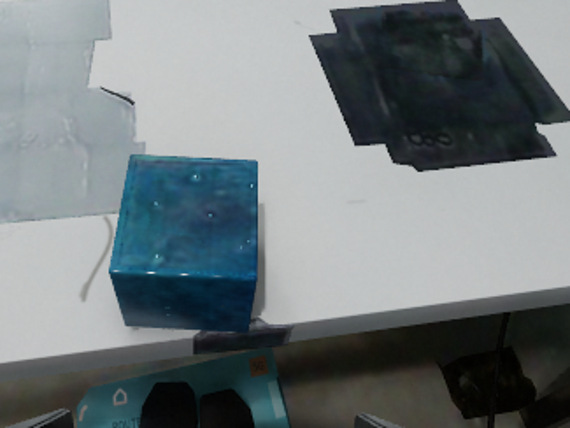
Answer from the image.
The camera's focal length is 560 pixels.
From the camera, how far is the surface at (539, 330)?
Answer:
1.139 metres
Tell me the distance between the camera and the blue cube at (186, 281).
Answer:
0.225 metres
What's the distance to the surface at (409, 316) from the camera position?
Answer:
0.303 metres
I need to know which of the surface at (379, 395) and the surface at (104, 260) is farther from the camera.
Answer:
the surface at (379, 395)
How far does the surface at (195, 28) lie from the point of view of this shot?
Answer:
0.379 metres
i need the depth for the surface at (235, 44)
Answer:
0.375 metres
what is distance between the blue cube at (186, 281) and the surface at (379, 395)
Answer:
0.881 metres
